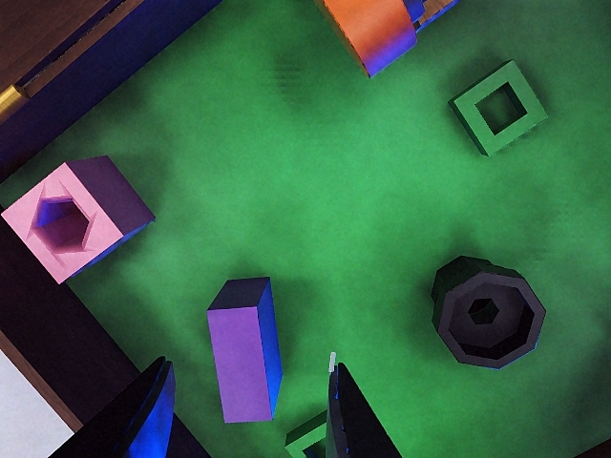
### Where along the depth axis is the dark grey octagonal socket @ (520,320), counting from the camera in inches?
about 5.7 inches

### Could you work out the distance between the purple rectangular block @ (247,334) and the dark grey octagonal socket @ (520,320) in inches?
about 3.1 inches

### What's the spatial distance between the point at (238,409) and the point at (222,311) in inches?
about 1.3 inches

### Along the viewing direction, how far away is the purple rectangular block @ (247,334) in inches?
about 5.6 inches

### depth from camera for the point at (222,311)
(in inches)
about 5.6 inches

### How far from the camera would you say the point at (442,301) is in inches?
about 5.4 inches

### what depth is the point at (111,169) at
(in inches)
about 6.2 inches

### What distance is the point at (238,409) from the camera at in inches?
about 5.8 inches

